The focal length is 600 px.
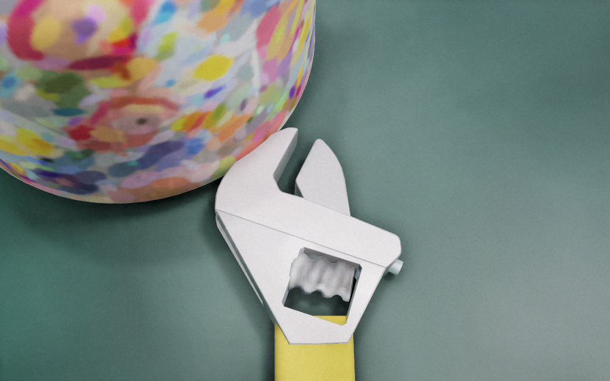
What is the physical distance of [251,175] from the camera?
0.17m

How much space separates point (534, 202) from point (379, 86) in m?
0.06

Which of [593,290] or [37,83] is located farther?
[593,290]

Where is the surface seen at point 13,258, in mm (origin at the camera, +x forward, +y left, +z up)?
(171, 84, -20)

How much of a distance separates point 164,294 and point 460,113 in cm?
10.8

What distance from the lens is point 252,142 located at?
16.8cm

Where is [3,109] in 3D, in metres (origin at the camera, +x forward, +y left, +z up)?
(0.126, 0.064, 0.017)

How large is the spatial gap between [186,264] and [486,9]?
0.14 metres

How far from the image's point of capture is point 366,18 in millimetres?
210

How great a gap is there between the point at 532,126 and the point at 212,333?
118 millimetres

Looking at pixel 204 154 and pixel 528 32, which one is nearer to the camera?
pixel 204 154

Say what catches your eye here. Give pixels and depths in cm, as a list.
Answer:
- yellow adjustable wrench [290, 228]: 16.2 cm

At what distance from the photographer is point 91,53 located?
0.11m

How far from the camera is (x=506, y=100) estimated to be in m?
0.20

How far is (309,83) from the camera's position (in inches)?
7.78

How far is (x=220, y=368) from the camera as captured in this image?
0.16 meters

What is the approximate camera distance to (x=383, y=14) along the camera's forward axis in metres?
0.21

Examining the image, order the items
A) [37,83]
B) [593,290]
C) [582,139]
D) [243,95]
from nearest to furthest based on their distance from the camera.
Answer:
[37,83], [243,95], [593,290], [582,139]
